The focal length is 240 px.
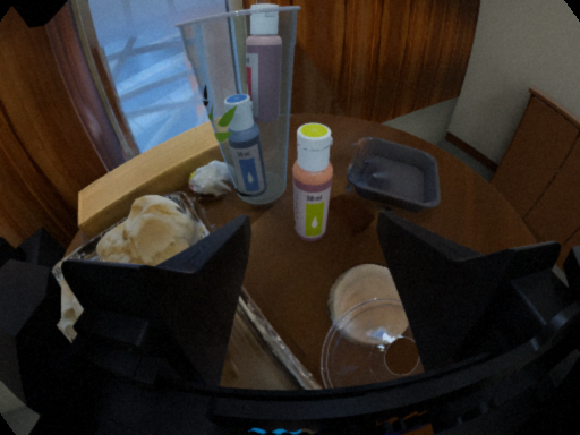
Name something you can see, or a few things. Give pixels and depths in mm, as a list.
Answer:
- crumpled white tissue [201,180]: 239 mm
- small bottle [314,187]: 166 mm
- grey plastic container [418,177]: 268 mm

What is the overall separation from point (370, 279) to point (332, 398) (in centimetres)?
15.7

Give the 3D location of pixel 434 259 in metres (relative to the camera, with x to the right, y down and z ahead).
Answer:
(0.045, 0.013, 0.066)

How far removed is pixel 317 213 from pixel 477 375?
6.48 inches

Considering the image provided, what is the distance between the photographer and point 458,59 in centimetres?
107.8

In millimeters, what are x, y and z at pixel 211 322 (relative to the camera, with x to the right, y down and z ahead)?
(-24, 31, 65)

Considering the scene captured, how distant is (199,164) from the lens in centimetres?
27.6

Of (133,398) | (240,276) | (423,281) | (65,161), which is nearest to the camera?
(133,398)

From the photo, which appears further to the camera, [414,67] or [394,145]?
[414,67]

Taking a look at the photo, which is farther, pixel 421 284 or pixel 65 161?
pixel 65 161

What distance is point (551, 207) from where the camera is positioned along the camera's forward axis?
2.741 feet

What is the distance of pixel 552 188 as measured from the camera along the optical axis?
0.795 m

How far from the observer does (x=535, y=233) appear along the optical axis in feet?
3.281

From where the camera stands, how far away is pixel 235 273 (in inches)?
3.39

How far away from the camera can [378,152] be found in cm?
29.2

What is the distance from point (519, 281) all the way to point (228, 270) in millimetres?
87

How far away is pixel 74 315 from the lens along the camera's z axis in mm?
134

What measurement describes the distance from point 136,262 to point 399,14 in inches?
43.36
